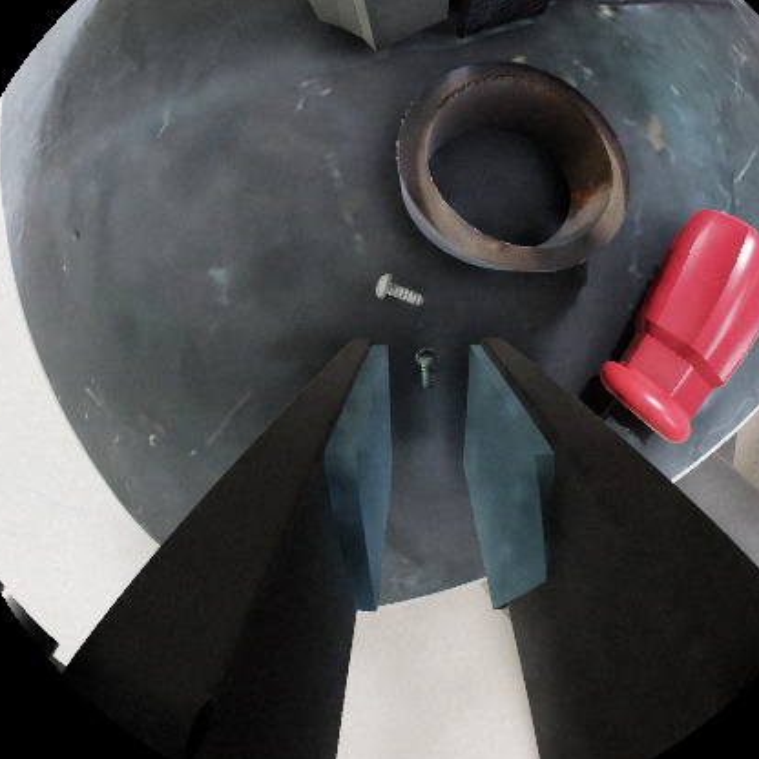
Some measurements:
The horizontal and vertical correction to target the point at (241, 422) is 4.8 cm left and 0.9 cm down.
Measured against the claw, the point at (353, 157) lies left.
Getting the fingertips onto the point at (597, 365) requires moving 4.3 cm right, 0.7 cm up and 0.7 cm forward.
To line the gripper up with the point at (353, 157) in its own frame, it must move 5.3 cm up.
